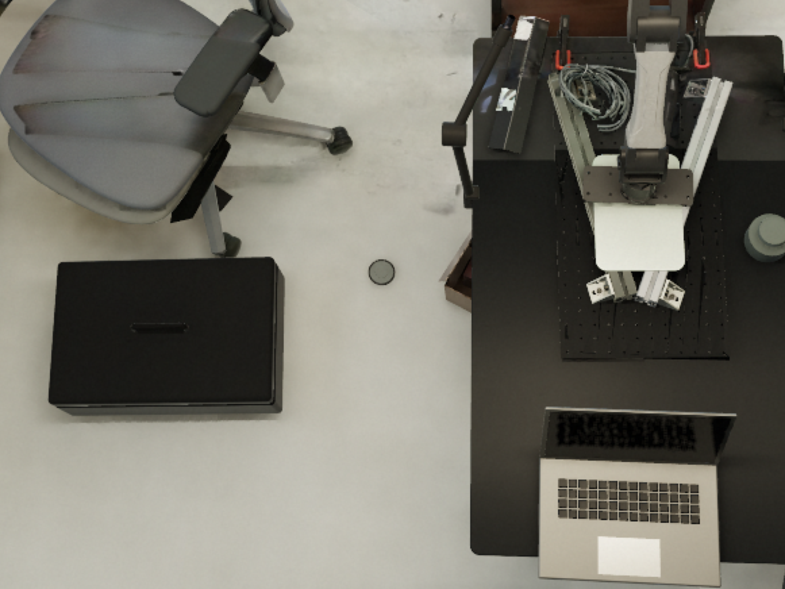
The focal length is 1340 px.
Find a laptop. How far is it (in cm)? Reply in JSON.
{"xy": [646, 495], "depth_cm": 235.3}
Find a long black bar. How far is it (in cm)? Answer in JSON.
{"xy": [512, 129], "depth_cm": 258.9}
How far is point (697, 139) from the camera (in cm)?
251.2
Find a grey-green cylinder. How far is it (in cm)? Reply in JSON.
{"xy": [762, 234], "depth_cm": 242.2}
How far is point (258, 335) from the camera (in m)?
3.074
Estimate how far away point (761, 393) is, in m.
2.406
